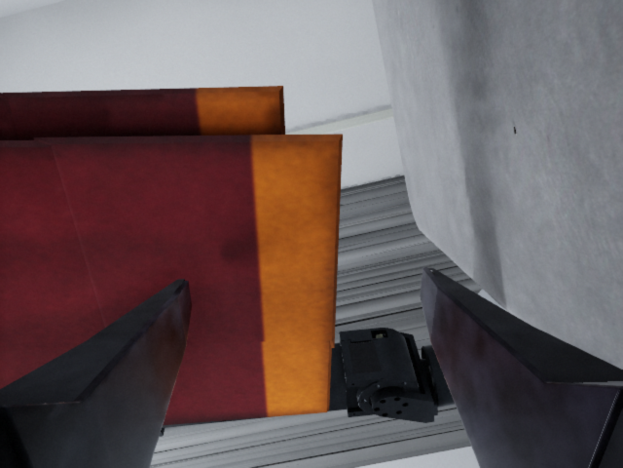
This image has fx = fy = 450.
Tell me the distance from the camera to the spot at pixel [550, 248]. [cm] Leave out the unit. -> 27.9
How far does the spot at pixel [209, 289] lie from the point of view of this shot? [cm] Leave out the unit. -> 14.3
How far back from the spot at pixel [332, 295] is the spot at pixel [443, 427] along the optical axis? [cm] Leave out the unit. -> 143.4
